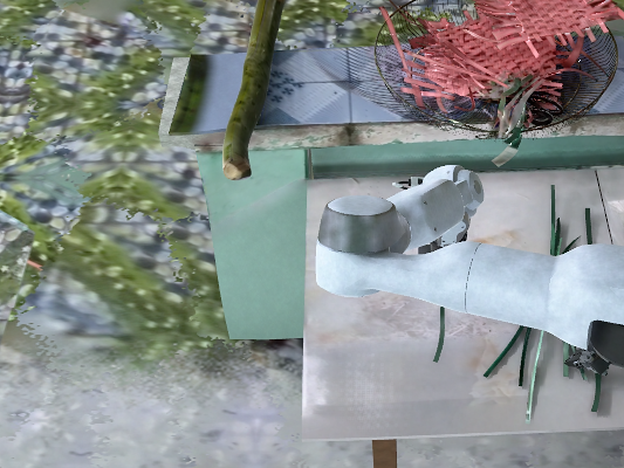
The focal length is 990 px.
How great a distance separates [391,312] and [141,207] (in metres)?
1.218

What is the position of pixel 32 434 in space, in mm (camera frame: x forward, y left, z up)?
(2396, 682, -489)

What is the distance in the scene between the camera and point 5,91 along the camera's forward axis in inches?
125.36

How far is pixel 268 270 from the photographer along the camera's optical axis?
2.319 metres

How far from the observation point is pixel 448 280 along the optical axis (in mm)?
1165

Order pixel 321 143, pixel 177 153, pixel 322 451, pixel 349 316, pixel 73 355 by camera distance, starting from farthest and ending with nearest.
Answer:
pixel 177 153, pixel 73 355, pixel 322 451, pixel 321 143, pixel 349 316

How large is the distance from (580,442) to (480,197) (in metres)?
1.029

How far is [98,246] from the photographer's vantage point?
9.048 ft

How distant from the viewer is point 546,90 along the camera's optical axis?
196.6 cm

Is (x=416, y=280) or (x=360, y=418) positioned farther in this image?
(x=360, y=418)

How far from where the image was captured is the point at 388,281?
3.925 feet

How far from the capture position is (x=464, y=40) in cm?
206.5

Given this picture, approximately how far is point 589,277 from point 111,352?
5.517 ft

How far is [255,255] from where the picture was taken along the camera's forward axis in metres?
2.278

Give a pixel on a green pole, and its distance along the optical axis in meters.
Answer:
(264, 13), 2.109 meters

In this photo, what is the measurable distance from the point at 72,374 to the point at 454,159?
1.119m

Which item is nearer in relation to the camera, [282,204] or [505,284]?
[505,284]

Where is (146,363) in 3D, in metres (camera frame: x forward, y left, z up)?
(2.511, 0.421, -0.330)
